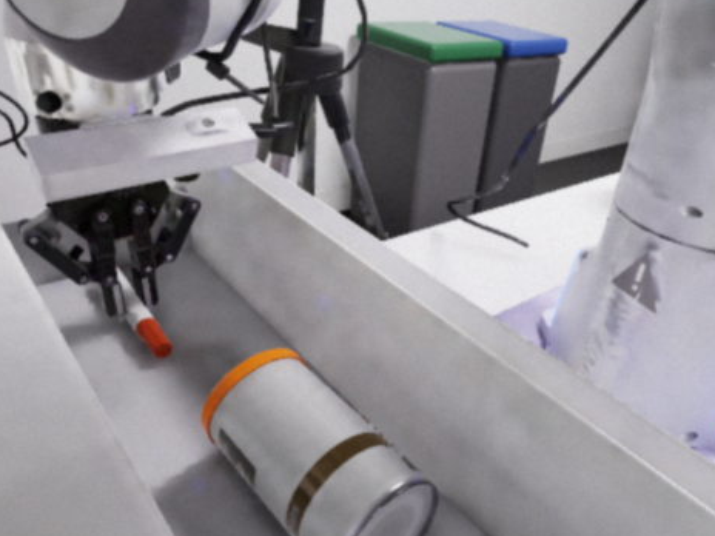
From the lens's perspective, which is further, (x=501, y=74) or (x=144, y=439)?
(x=501, y=74)

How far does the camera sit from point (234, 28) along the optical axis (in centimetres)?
35.1

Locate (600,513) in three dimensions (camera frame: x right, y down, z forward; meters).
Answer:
(0.117, 0.118, 0.279)

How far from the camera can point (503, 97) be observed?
2.083 meters

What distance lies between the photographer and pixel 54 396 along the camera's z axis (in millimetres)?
178

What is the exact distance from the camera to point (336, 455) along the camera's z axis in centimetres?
31.8

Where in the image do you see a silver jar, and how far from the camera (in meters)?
(333,456), 0.317 meters

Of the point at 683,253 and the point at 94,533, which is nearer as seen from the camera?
the point at 94,533

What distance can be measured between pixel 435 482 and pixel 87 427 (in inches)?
10.66

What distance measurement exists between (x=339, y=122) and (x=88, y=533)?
2.286 feet

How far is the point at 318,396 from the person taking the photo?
0.356 metres

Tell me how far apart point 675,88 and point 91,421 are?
0.333 metres

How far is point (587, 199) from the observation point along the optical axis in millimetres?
800

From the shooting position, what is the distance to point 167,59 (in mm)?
297

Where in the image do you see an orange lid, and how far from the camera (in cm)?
(222, 387), 37.0 cm

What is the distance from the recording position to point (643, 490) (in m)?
0.255

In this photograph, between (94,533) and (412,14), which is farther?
(412,14)

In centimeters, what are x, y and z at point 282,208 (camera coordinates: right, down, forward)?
(-5.6, -4.5, 46.2)

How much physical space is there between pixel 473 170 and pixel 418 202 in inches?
10.48
